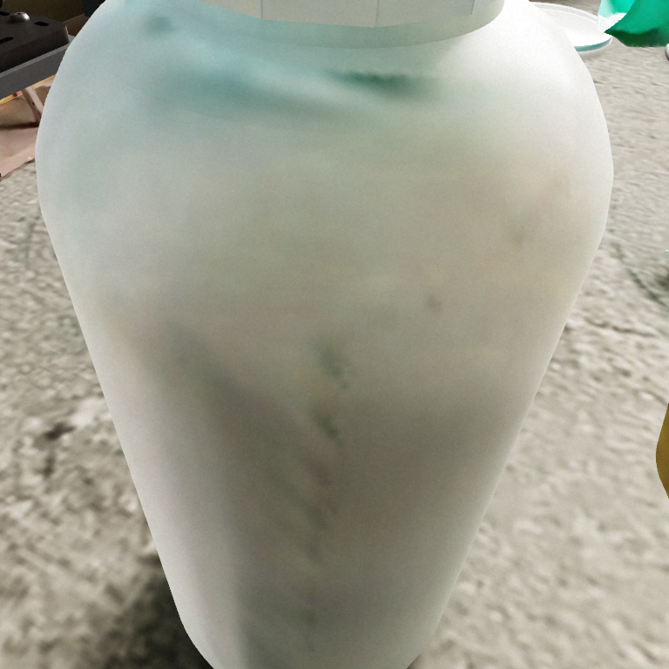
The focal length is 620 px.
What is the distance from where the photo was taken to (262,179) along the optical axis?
0.054 metres

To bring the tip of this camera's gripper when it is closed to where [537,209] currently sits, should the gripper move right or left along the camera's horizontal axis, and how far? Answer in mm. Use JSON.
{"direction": "right", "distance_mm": 20}

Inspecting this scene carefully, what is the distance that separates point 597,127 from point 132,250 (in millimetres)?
51

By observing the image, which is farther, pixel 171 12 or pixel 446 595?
pixel 446 595

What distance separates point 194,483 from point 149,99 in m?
0.049

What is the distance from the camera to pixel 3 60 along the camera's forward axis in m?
0.381

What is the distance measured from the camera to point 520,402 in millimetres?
82

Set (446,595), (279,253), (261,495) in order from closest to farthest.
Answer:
1. (279,253)
2. (261,495)
3. (446,595)

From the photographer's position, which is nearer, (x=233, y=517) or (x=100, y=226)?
(x=100, y=226)

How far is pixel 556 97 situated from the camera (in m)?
0.062

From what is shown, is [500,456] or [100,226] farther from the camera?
[500,456]

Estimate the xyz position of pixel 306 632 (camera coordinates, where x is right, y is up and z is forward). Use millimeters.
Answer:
(-5, -53, 110)

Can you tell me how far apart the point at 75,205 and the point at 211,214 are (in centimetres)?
1.7

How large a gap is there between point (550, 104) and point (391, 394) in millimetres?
33

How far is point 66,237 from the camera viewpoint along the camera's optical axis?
65 millimetres

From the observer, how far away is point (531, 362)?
7.5 centimetres

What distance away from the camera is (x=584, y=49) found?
1.464 feet

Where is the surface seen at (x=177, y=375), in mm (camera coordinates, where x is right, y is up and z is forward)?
(-17, -4, 67)

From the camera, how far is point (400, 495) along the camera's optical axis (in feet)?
0.264

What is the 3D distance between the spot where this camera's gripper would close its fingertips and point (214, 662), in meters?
0.086

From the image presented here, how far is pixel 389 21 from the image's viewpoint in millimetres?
55

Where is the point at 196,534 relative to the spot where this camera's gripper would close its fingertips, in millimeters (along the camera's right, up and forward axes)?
(-20, -17, 7)

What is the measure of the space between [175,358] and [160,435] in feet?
0.059

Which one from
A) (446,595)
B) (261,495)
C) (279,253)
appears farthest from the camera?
(446,595)

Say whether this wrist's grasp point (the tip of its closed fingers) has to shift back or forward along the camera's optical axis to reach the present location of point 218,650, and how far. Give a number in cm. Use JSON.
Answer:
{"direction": "forward", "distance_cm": 4.5}

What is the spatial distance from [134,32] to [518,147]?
0.129 ft

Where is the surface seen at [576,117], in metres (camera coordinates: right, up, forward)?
(0.025, 0.022, 0.064)
